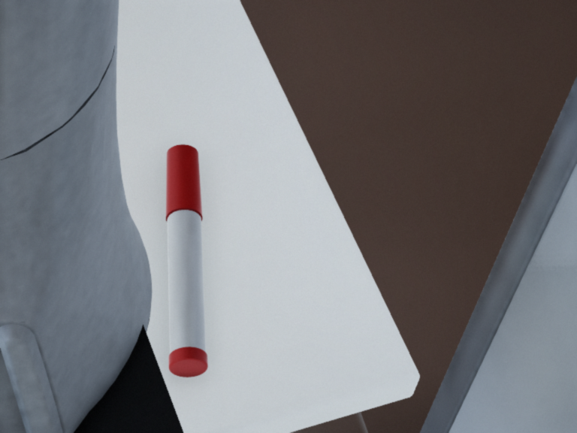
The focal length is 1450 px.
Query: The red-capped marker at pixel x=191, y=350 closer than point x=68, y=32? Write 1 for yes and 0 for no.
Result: 0
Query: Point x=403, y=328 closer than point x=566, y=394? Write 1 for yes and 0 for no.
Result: 0
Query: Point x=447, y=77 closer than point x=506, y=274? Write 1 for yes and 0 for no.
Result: 0
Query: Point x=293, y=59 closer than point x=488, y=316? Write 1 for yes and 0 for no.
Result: 0
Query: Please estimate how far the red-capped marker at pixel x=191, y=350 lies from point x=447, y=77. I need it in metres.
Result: 1.10 m
